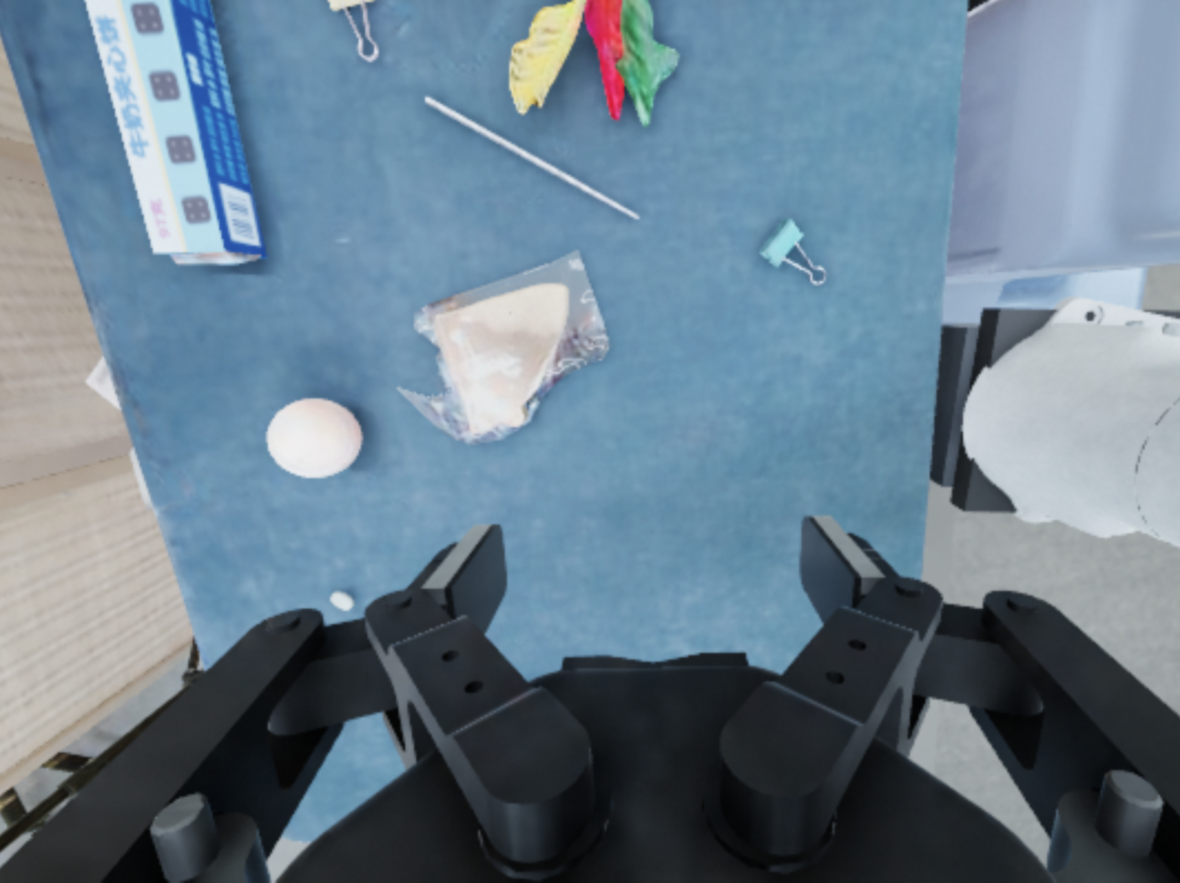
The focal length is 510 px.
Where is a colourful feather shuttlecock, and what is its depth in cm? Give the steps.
Pixel: (620, 69)
Opposite edges: (511, 49), (677, 64)
Span in pixels = √((677 − 511)² + (64 − 49)²) = 167 px
True span ≈ 11.6 cm
Distance = focal length × true span ÷ span in pixels = 510 × 11.6 ÷ 167 = 35.4 cm
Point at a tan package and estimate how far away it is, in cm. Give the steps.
Pixel: (523, 313)
Opposite edges: (402, 394), (604, 321)
Span in pixels = √((604 − 402)² + (394 − 321)²) = 215 px
True span ≈ 18.2 cm
Distance = focal length × true span ÷ span in pixels = 510 × 18.2 ÷ 215 = 43.2 cm
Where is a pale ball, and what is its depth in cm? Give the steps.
Pixel: (326, 443)
Opposite edges: (314, 398), (314, 478)
Span in pixels = 478 − 398 = 80 px
True span ≈ 6.2 cm
Distance = focal length × true span ÷ span in pixels = 510 × 6.2 ÷ 80 = 39.5 cm
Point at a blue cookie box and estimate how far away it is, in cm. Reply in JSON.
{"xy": [209, 191], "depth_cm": 35.8}
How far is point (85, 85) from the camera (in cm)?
37.9
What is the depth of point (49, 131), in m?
0.39
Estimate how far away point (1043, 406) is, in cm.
35.7
